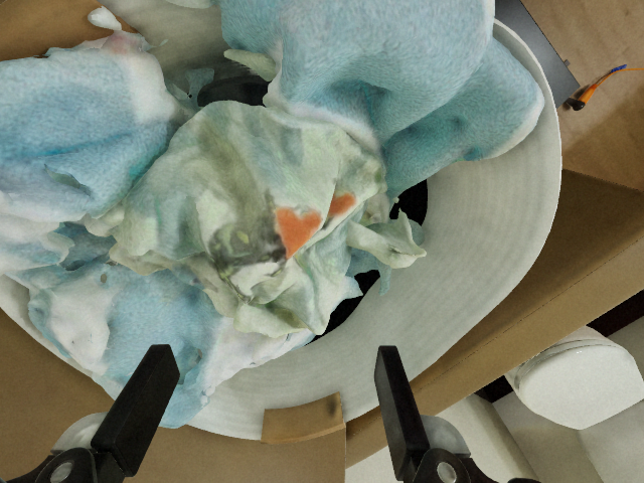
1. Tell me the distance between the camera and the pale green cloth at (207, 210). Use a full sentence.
The camera is separated from the pale green cloth at (207, 210) by 15.0cm.
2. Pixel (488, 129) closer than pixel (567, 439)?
yes
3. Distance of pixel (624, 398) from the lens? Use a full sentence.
The estimated depth of pixel (624, 398) from the camera is 98.3cm.
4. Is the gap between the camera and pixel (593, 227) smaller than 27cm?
no
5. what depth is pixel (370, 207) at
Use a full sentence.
The range from the camera to pixel (370, 207) is 27.9cm.
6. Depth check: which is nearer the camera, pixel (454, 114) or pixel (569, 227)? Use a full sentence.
Of pixel (454, 114) and pixel (569, 227), the lower depth value goes to pixel (454, 114).
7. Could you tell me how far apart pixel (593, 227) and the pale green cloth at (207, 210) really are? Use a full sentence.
Taking depth into account, pixel (593, 227) and the pale green cloth at (207, 210) are 47.5cm apart.
